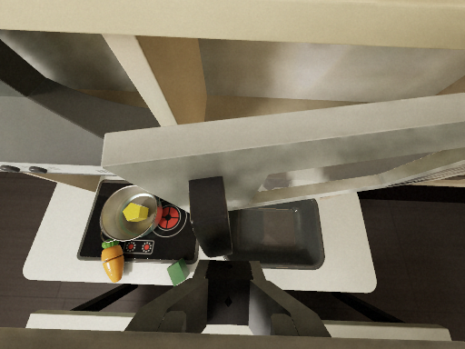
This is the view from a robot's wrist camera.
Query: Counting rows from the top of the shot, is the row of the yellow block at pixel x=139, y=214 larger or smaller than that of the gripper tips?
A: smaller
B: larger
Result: A: smaller
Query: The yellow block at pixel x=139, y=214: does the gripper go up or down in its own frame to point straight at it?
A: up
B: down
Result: B: down
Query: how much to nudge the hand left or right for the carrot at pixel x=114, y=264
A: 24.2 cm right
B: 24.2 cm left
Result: B: 24.2 cm left
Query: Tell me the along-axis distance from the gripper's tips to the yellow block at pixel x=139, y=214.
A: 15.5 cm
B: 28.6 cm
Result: B: 28.6 cm
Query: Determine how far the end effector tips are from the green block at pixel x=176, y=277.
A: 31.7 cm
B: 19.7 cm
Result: A: 31.7 cm
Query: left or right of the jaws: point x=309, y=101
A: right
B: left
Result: A: right
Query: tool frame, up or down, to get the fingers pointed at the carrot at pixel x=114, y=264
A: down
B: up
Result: A: down
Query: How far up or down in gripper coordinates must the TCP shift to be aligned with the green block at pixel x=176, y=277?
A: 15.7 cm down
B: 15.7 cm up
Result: A: 15.7 cm down
